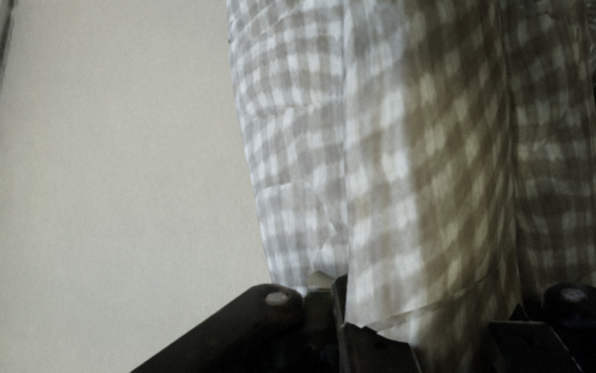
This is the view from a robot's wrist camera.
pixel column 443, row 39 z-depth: 101mm.
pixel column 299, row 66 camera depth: 150mm.
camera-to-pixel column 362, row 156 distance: 100mm.
